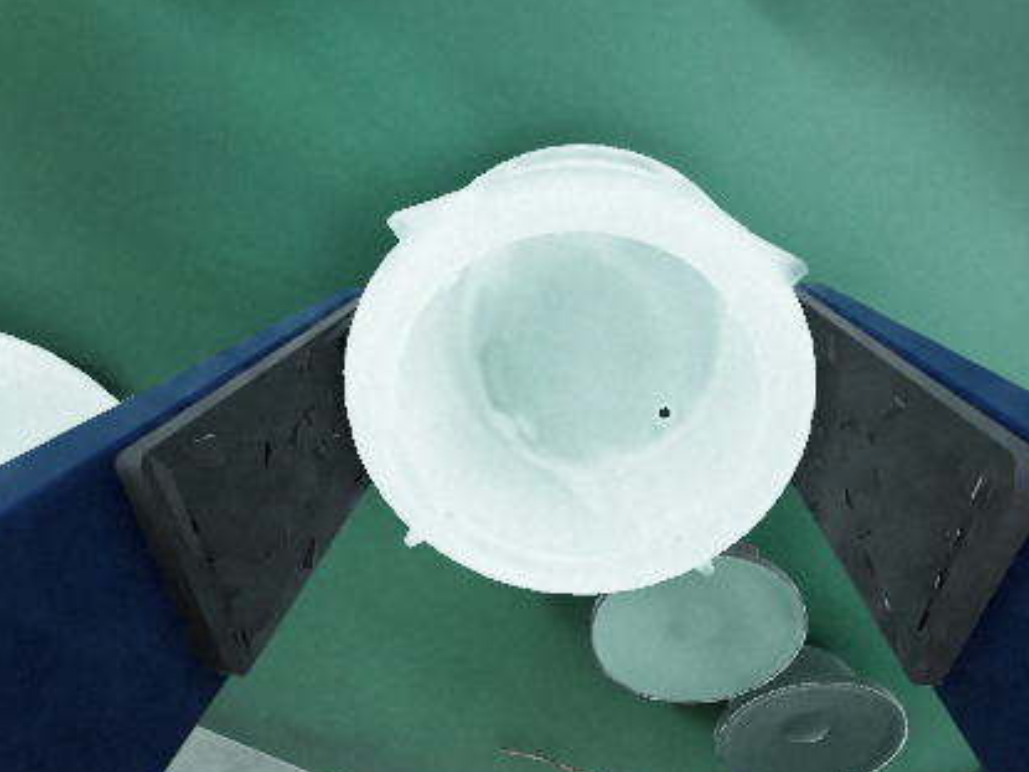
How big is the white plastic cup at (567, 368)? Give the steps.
Actual span ≈ 6.0 cm
Edges: (344, 368), (815, 368)
Apparent span = 815 - 344 = 471 px
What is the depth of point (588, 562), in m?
0.083
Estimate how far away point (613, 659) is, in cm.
13.3
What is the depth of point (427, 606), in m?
0.152
